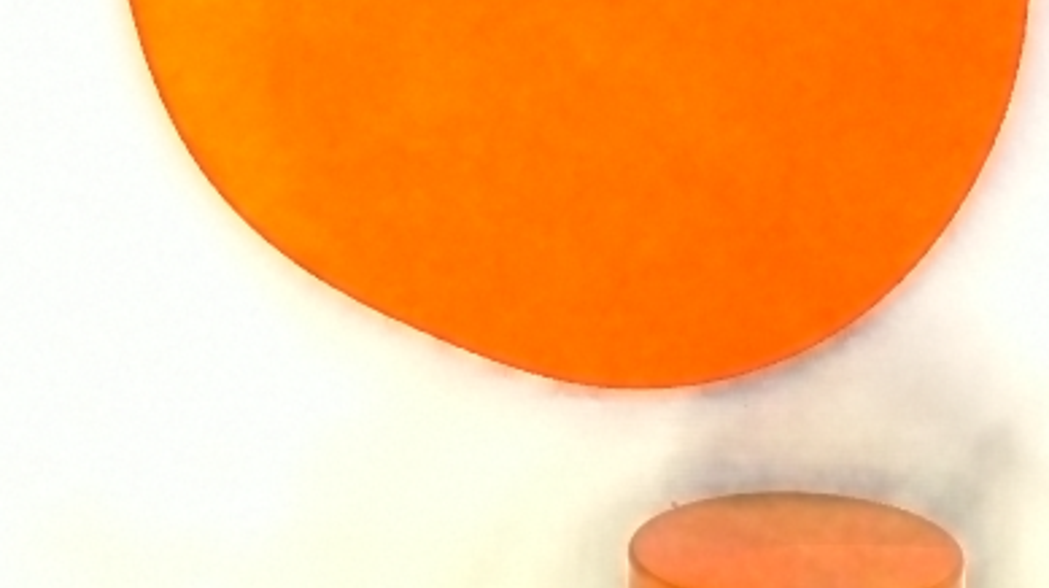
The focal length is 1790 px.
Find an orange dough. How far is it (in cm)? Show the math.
Pixel: (683, 36)
Opposite edges: (129, 6), (1027, 6)
Size in the image = 1027 − 129 = 898 px
Physical size ≈ 8.9 cm
Depth = focal length × physical size ÷ size in the image = 1790 × 8.9 ÷ 898 = 17.7 cm
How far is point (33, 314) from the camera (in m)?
0.193
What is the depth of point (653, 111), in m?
0.179
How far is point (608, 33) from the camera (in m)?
0.177
